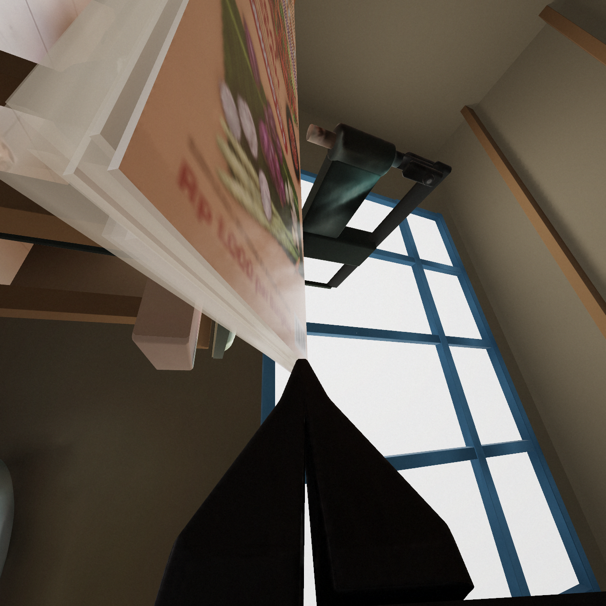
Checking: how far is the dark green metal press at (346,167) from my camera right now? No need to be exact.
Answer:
roughly 0.31 m
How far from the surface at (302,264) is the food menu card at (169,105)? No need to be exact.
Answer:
roughly 0.12 m
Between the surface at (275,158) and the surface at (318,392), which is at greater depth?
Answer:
the surface at (275,158)
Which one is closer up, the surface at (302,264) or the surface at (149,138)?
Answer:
the surface at (149,138)
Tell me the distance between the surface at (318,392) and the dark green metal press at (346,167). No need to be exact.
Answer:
roughly 0.31 m
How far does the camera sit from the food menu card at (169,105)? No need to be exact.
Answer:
roughly 0.03 m
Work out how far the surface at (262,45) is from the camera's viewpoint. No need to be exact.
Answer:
roughly 0.10 m
